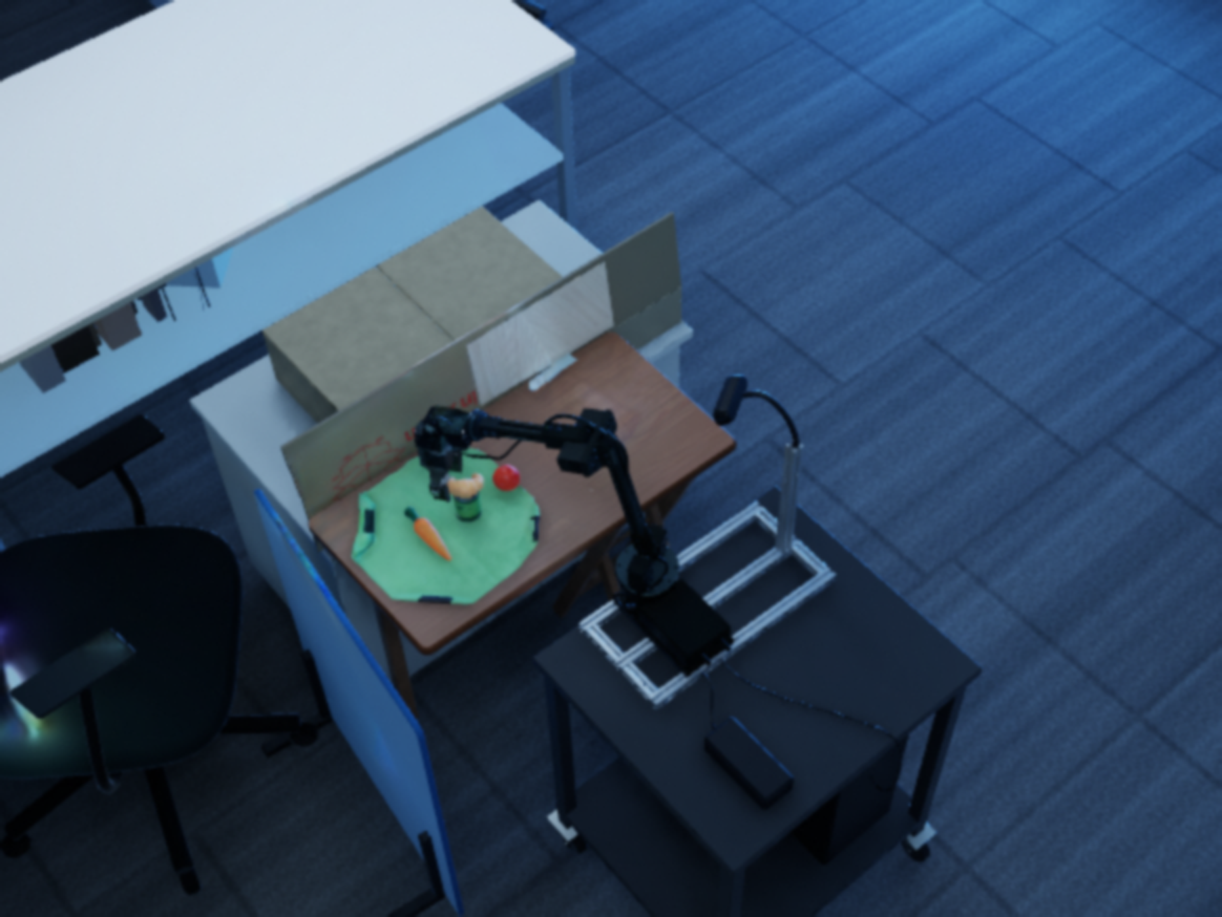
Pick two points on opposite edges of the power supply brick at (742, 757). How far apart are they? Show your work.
True span ≈ 14.1 cm
Edges: (715, 729), (781, 798)
Span in pixels = √((781 − 715)² + (798 − 729)²) = 95 px
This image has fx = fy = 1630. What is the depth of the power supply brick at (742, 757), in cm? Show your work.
Depth = focal length × true span ÷ span in pixels = 1630 × 14.1 ÷ 95 = 241.9 cm
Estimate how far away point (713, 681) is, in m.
2.553
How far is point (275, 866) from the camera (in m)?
3.086
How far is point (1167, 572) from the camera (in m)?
3.460
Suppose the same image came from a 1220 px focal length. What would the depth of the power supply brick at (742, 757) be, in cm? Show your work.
Depth = focal length × true span ÷ span in pixels = 1220 × 14.1 ÷ 95 = 181.1 cm
